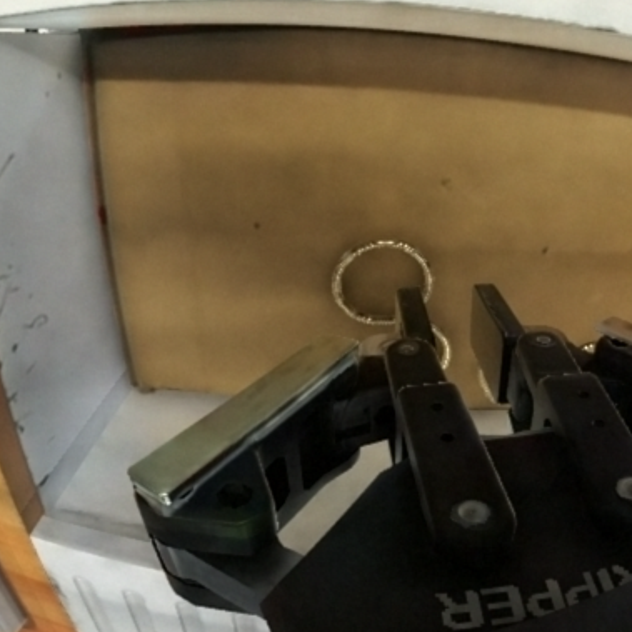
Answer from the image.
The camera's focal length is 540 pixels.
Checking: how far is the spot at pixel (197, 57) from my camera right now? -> 15.7 centimetres from the camera.
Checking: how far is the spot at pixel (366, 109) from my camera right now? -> 16.2 centimetres from the camera.
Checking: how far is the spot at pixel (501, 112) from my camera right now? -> 15.7 centimetres from the camera.
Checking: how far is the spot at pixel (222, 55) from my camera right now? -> 15.6 centimetres from the camera.
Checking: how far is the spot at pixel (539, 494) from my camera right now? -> 8.0 centimetres from the camera.
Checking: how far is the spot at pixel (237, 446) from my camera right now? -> 9.1 centimetres from the camera.
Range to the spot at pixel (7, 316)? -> 13.8 centimetres from the camera.
